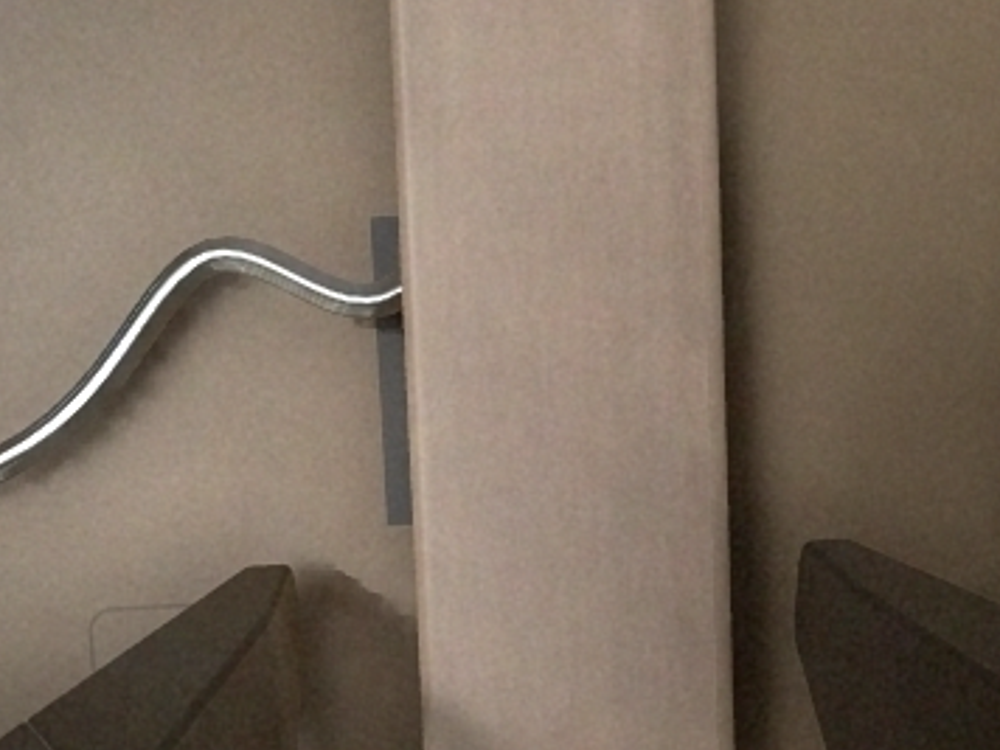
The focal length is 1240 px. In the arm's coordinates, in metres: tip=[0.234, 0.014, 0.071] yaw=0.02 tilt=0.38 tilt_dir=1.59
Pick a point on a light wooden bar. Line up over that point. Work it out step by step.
Light wooden bar: pixel (571, 212)
Spot straight below the gripper: (545, 600)
Offset right in the picture ≈ 0.003 m
Offset up in the picture ≈ 0.035 m
Picture right, in the arm's axes = (cos(yaw), sin(yaw)) = (cos(0.02), sin(0.02)) = (1.000, 0.020)
Picture up, in the arm's axes = (-sin(yaw), cos(yaw)) = (-0.020, 1.000)
Move = offset right · picture right + offset up · picture up = 0.003 · (1.000, 0.020) + 0.035 · (-0.020, 1.000) = (0.002, 0.035) m
New position = tip + move = (0.234, 0.014) + (0.002, 0.035) = (0.236, 0.049) m
Distance to move = √(0.002² + 0.035²) = 0.035 m
Already lined up (within 0.02 m)? 0.035 ≥ 0.02, so no
